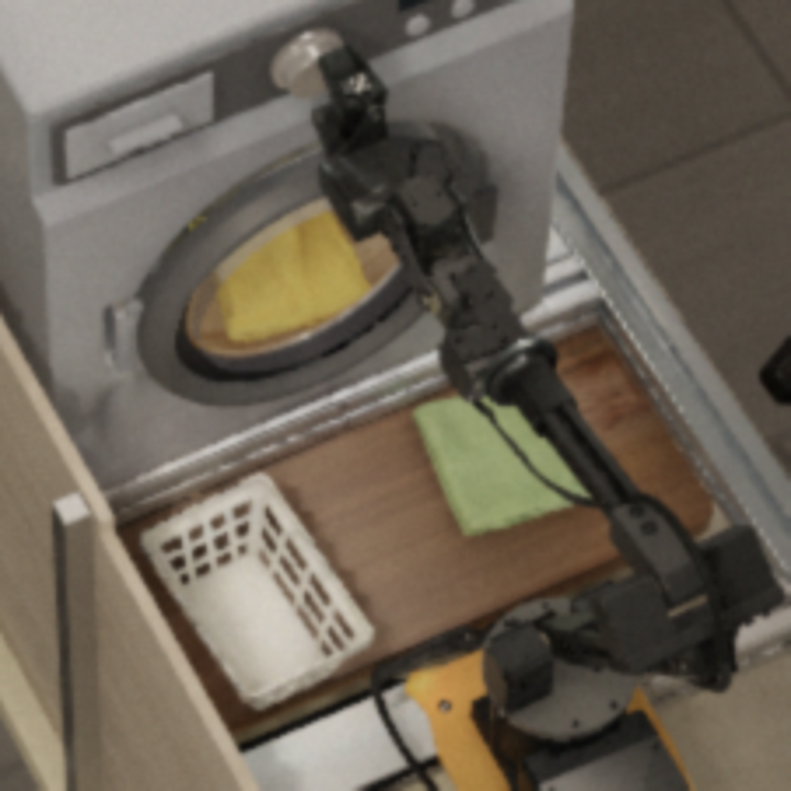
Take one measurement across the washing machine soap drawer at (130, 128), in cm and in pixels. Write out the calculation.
True size ≈ 10.1 cm
Edge pixels: (66, 155), (212, 95)
Apparent size = √((212 - 66)² + (155 - 95)²) = 158 px
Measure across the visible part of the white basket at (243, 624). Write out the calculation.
True size ≈ 10.2 cm
Edge pixels: (196, 629), (317, 548)
Apparent size = √((317 - 196)² + (629 - 548)²) = 146 px
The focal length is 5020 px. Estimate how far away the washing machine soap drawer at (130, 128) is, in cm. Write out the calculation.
Depth = focal length × true size / apparent size = 5020 × 10.1 / 158 = 320.9 cm
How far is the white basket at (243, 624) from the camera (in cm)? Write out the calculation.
Depth = focal length × true size / apparent size = 5020 × 10.2 / 146 = 350.7 cm
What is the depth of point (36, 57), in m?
3.102
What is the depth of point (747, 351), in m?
4.553
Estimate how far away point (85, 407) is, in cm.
335.0
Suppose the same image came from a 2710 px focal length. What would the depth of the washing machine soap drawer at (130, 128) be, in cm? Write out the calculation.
Depth = focal length × true size / apparent size = 2710 × 10.1 / 158 = 173.2 cm
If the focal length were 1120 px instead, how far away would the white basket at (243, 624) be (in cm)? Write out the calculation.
Depth = focal length × true size / apparent size = 1120 × 10.2 / 146 = 78.2 cm
